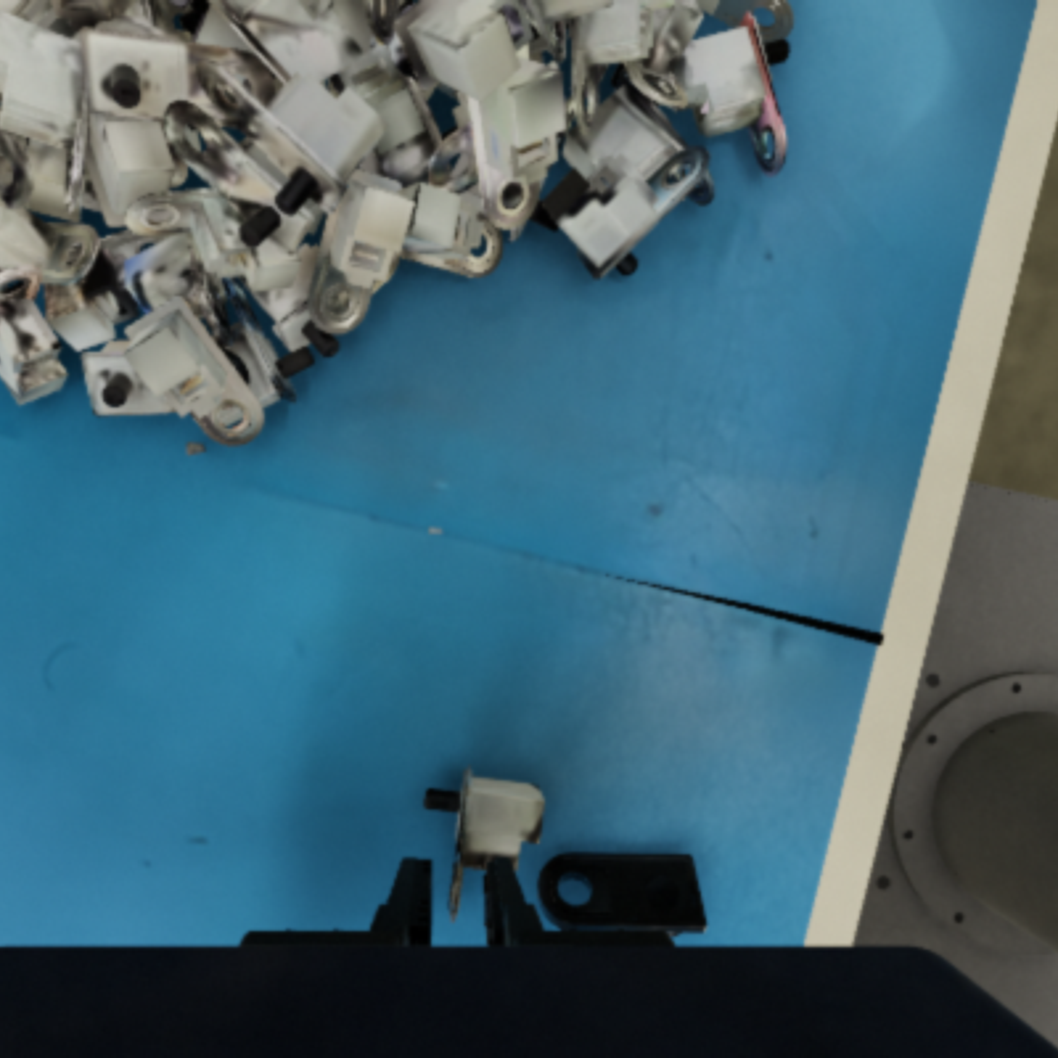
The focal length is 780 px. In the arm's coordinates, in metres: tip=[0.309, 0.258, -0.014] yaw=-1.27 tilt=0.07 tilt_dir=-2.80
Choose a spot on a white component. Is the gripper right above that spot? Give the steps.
White component: at (30, 371)
Spot straight below the gripper: (455, 829)
Offset right in the image ≈ -0.115 m
Offset up in the image ≈ 0.131 m
Image right, in the arm's axes = (cos(yaw), sin(yaw)) = (cos(-1.27), sin(-1.27)) = (0.296, -0.955)
Image up, in the arm's axes = (-sin(yaw), cos(yaw)) = (0.955, 0.296)
Move = offset right × image right + offset up × image up = -0.115 × (0.296, -0.955) + 0.131 × (0.955, 0.296) = (0.091, 0.149) m
Target = tip + move = (0.309, 0.258) + (0.091, 0.149) = (0.400, 0.407) m
Distance to move = √(0.091² + 0.149²) = 0.175 m
Lined up (within 0.02 m)? 0.175 ≥ 0.02, so no
